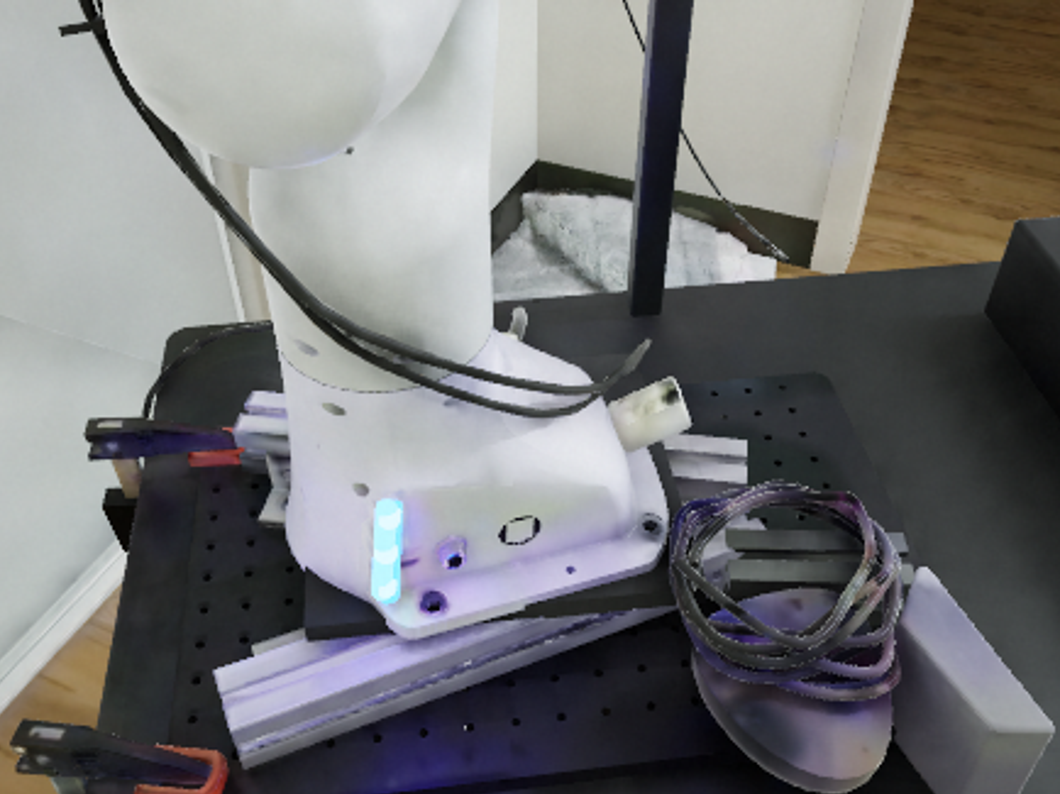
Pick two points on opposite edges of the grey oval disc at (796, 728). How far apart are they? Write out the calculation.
True size ≈ 8.9 cm
Endpoints: (708, 708), (886, 750)
Size in pixels = √((886 - 708)² + (750 - 708)²) = 183 px
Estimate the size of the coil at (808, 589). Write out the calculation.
True size ≈ 12.2 cm
Endpoints: (671, 585), (903, 593)
Size in pixels = √((903 - 671)² + (593 - 585)²) = 232 px
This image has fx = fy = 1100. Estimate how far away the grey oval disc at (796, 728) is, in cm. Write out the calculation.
Distance = focal length · true size / size in pixels = 1100 · 8.9 / 183 = 53.5 cm
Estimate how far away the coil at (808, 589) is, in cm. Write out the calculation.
Distance = focal length · true size / size in pixels = 1100 · 12.2 / 232 = 57.8 cm
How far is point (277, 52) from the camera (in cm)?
32.9
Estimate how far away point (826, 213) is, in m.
2.165
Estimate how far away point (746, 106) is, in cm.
210.4
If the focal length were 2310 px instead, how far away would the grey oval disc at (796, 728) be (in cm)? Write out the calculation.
Distance = focal length · true size / size in pixels = 2310 · 8.9 / 183 = 112.3 cm
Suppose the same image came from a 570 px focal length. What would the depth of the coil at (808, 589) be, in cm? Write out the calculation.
Distance = focal length · true size / size in pixels = 570 · 12.2 / 232 = 30.0 cm
